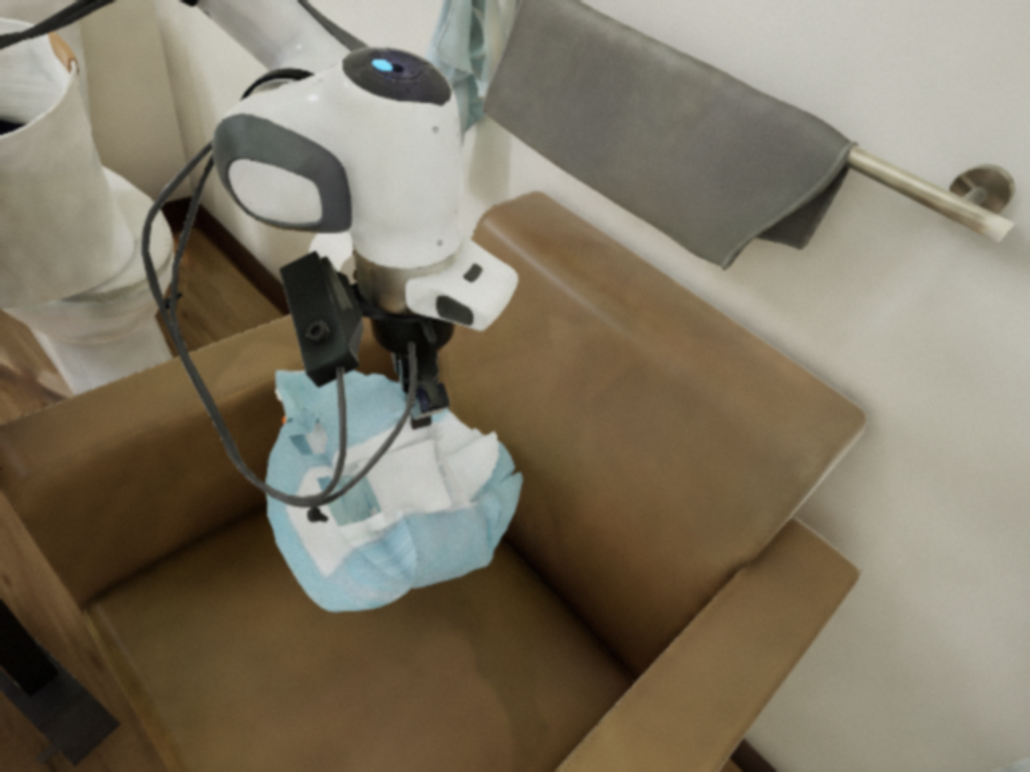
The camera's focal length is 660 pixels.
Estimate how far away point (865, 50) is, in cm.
62.4
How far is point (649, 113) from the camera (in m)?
0.711
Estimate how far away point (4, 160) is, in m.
0.989
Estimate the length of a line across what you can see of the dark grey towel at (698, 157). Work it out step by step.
Real span ~ 42.9 cm
Opposite edges: (499, 61), (823, 218)
Span in the image = sqrt((823 - 499)**2 + (218 - 61)**2) = 360 px
